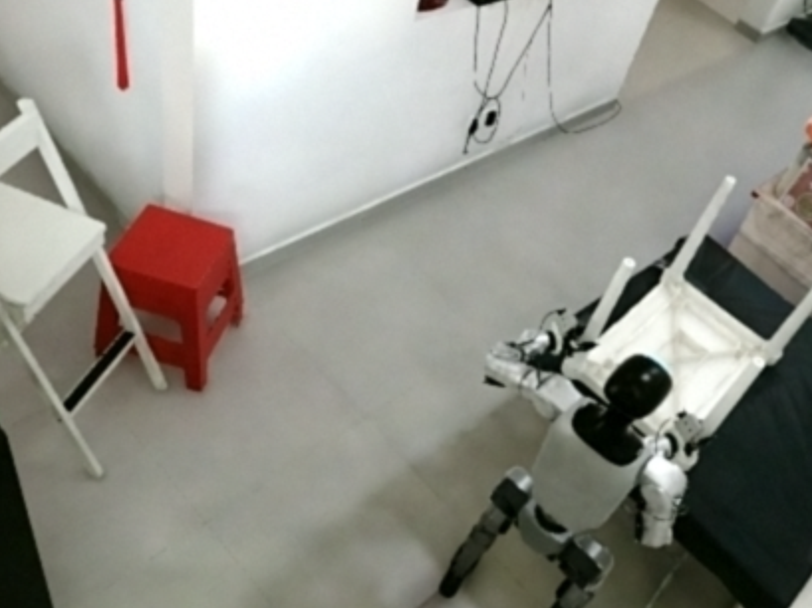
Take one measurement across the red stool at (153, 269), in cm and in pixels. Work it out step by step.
Real size ≈ 41.1 cm
Opposite edges: (113, 246), (225, 310)
Size in pixels = sqrt((225 - 113)^2 + (310 - 246)^2) = 129 px
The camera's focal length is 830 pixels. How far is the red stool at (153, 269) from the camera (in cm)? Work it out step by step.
Depth = focal length * real size / size in pixels = 830 * 41.1 / 129 = 264.4 cm
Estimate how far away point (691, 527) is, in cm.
204.3
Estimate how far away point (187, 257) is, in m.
2.500
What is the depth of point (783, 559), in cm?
202.5
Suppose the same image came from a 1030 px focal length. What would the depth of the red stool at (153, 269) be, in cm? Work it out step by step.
Depth = focal length * real size / size in pixels = 1030 * 41.1 / 129 = 328.2 cm
